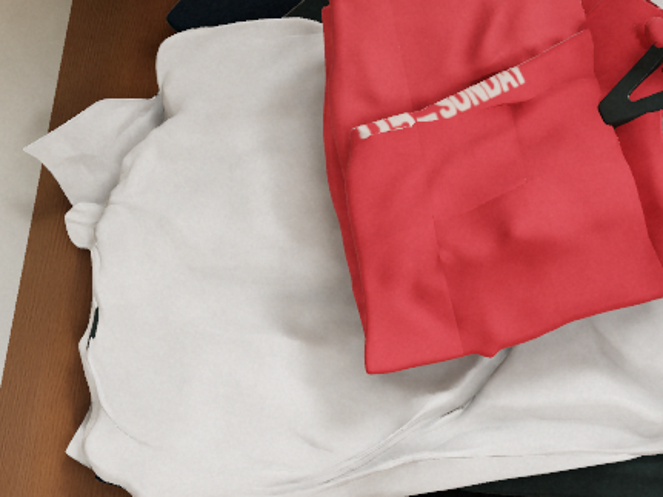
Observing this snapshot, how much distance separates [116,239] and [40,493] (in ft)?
0.496

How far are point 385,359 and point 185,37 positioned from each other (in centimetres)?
28.8

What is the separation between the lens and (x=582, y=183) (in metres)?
0.420

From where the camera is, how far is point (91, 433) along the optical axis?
0.527 m

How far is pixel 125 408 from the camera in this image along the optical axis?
52.8 cm

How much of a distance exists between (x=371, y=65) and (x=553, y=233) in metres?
0.141

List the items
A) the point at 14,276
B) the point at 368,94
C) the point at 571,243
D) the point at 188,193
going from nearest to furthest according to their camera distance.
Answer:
the point at 571,243 → the point at 368,94 → the point at 188,193 → the point at 14,276

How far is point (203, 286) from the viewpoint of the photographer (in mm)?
556

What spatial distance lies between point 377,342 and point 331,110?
0.431 feet

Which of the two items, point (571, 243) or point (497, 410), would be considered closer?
point (571, 243)

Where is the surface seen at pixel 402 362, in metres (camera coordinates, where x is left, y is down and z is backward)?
(-0.033, 0.053, -0.450)

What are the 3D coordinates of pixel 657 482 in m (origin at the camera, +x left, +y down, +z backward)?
(-0.147, 0.105, -0.425)

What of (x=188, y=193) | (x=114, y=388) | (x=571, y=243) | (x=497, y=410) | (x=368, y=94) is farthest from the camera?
(x=188, y=193)

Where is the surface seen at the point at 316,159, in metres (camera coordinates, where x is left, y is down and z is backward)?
(0.009, -0.051, -0.555)

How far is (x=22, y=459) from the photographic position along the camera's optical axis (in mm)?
563

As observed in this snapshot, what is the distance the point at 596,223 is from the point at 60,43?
465 mm

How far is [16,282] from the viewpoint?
0.625 meters

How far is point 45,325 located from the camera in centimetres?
60.6

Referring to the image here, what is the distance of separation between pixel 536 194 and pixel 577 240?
0.027 meters

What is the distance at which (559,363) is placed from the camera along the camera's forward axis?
0.461 metres

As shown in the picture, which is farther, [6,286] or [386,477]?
[6,286]

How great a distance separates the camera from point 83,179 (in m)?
0.637
